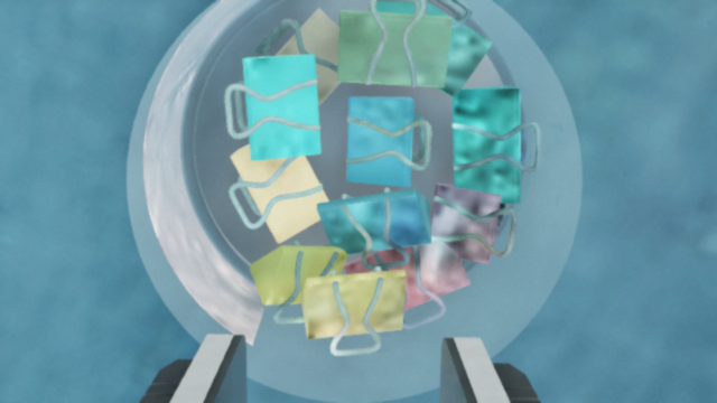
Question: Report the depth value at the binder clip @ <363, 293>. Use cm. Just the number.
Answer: 21.0

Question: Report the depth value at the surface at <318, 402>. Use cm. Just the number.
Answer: 25.4

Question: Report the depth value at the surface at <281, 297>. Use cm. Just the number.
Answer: 22.3

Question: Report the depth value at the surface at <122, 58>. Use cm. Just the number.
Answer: 23.3

